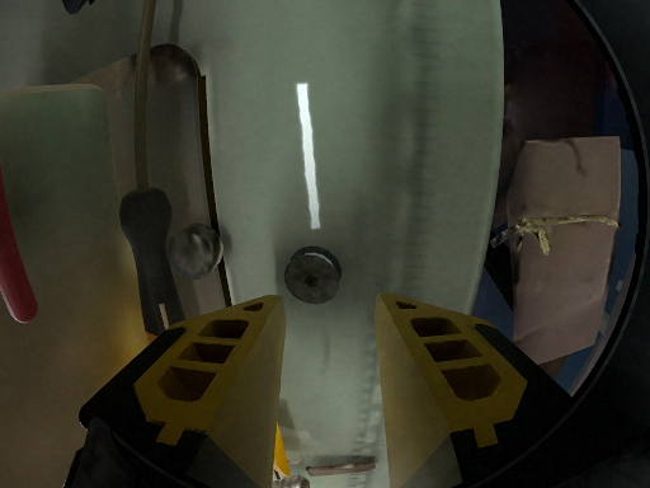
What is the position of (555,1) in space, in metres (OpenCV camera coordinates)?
(0.453, -0.475, 0.325)

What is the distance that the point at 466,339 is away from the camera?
0.202 feet

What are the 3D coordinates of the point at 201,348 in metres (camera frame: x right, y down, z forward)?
(-0.029, 0.025, 0.064)

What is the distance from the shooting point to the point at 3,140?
0.052m

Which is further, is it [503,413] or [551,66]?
[551,66]

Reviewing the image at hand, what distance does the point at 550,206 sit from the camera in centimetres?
32.6

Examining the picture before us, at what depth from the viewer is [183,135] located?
0.353 ft

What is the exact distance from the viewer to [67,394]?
0.258 ft

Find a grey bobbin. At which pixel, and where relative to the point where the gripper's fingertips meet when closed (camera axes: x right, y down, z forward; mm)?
(305, 261), offset (-9, -15, 13)

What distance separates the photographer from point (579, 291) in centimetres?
36.1

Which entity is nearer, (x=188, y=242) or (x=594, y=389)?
(x=594, y=389)

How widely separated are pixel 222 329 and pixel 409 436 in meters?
0.055

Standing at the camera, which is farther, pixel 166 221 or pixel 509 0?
pixel 509 0

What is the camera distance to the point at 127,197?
0.098 meters

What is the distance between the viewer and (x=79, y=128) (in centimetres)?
8.6

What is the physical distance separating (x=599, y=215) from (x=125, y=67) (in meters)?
0.542

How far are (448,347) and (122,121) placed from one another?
0.152 metres

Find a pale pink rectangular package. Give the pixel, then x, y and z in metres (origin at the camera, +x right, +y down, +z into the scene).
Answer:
(563, 223), at (0.328, -0.029, 0.323)

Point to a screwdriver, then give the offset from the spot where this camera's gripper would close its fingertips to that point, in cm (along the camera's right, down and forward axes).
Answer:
(155, 219), offset (-6.7, -3.1, 0.3)

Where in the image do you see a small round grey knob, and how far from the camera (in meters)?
[206,248], 0.111 meters

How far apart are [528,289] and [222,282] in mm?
432
